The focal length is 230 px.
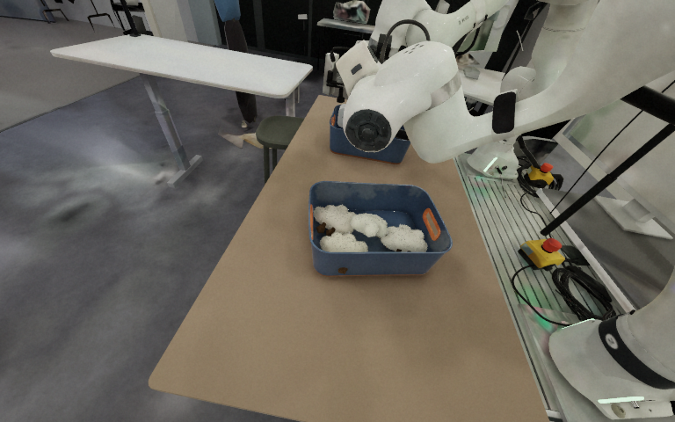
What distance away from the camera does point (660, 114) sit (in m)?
0.244

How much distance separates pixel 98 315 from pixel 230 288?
126.6 centimetres

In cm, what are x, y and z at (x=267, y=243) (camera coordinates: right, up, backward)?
(-15.5, -7.3, -52.0)

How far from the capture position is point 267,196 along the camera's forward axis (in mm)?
625

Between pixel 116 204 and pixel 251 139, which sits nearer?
pixel 116 204

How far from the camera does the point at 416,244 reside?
1.650ft

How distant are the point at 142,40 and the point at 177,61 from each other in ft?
1.687

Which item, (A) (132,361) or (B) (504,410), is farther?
(A) (132,361)

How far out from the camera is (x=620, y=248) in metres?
0.775

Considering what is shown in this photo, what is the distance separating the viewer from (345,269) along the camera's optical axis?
17.83 inches

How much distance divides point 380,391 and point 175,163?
7.610 feet

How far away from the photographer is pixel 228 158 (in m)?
2.154

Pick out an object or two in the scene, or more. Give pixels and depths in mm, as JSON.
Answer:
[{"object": "white plush toy", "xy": [415, 243], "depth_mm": 503}]

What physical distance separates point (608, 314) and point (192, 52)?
2234 mm

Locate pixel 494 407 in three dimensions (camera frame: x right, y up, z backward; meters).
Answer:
(0.241, -0.301, -0.360)

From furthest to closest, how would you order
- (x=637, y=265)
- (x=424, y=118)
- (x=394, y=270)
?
(x=637, y=265), (x=394, y=270), (x=424, y=118)

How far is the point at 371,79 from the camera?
391 mm

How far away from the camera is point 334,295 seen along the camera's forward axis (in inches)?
17.90
